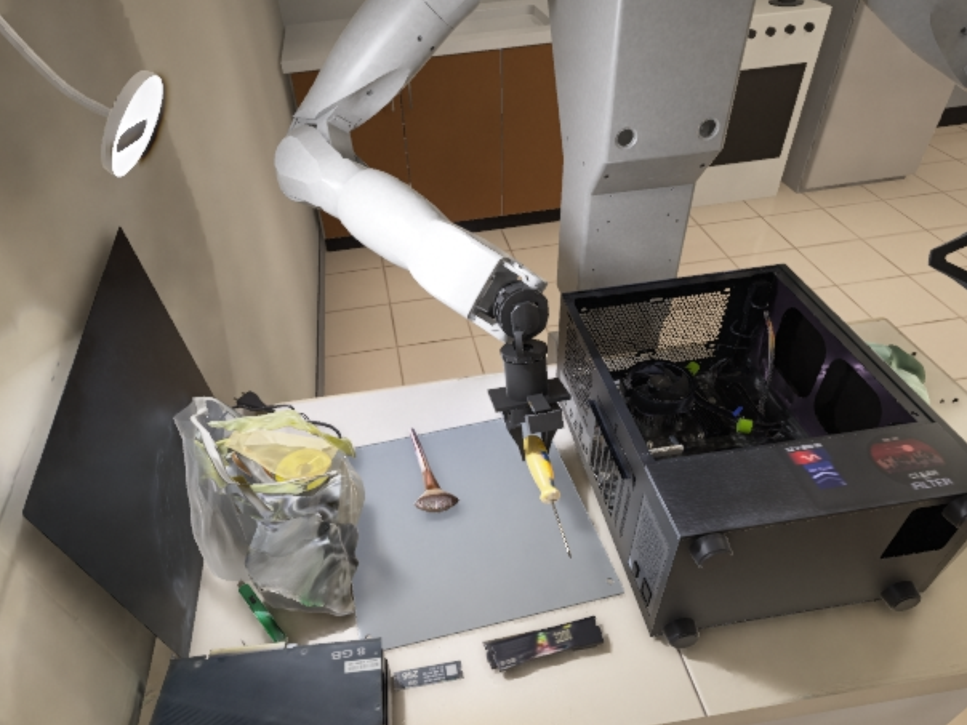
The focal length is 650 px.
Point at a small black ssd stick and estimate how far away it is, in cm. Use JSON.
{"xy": [420, 672], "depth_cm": 74.9}
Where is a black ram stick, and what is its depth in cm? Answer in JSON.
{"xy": [533, 644], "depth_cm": 75.4}
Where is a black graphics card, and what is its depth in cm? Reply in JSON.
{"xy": [317, 722], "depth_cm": 66.7}
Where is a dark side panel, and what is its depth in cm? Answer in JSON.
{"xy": [106, 511], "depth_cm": 66.7}
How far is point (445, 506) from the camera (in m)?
0.906
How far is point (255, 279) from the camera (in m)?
1.667
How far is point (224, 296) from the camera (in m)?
1.356
